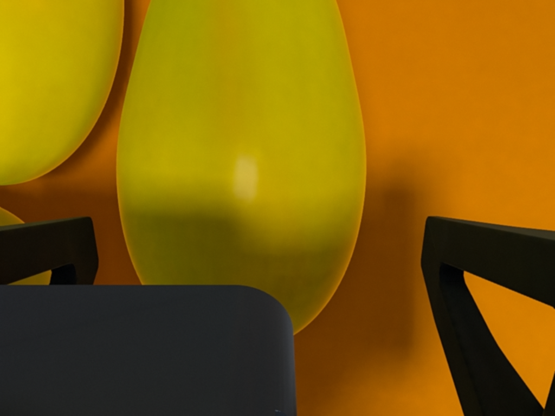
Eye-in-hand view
Operator: Would the gripper have to move left or right to meet the spot at pixel <73, 107>?
A) left
B) right
Robot: A)
Operator: Would the gripper have to move left or right to meet the spot at pixel <70, 0>?
A) right
B) left
Robot: B)
Operator: Would the gripper have to move left or right to meet the spot at pixel <166, 0>?
A) right
B) left
Robot: B)
Operator: What is the projected distance from the fingertips to the spot at pixel <166, 0> along the approach direction? I need it in cm.
Robot: 0.8 cm
Operator: What is the forward (approach-axis) distance from the jaw tips to the spot at pixel <70, 0>? I need it in cm.
Robot: 0.5 cm
Operator: Estimate how far from the lens the spot at pixel <73, 107> is.
A) 12.6 cm
B) 3.5 cm
C) 1.8 cm
D) 6.6 cm
Robot: A)
